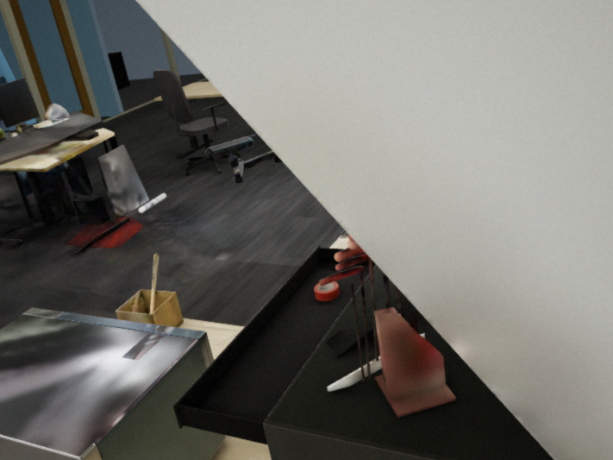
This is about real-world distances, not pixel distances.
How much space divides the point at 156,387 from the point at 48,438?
0.206m

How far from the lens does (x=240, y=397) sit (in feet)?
3.501

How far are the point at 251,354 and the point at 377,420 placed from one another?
15.80 inches

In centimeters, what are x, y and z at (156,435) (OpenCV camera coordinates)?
(-29.1, 39.9, 120.3)

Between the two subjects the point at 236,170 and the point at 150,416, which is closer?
the point at 150,416

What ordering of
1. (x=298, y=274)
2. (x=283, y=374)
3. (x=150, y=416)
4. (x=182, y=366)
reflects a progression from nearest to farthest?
(x=283, y=374)
(x=150, y=416)
(x=182, y=366)
(x=298, y=274)

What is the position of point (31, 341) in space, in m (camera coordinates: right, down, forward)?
(-0.632, 0.256, 1.421)

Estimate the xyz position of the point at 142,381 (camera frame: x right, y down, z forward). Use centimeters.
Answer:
(-31.8, 29.5, 120.4)

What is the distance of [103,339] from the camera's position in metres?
1.376

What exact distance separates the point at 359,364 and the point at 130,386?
0.496m

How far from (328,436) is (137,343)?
65.3cm

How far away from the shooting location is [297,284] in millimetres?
1378

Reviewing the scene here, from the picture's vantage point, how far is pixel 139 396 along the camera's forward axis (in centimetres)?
116.2

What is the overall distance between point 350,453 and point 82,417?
568 mm

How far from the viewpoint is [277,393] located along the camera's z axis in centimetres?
106.0

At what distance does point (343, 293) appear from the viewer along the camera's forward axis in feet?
4.383

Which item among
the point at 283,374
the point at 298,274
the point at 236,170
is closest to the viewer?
the point at 283,374

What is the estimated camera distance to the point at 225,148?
2067 mm

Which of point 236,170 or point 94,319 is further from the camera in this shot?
point 236,170

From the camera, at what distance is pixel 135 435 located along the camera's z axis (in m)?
1.150

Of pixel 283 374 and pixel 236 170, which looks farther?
pixel 236 170

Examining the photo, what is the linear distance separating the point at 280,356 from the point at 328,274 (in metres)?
0.314

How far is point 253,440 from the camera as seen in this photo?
965 mm
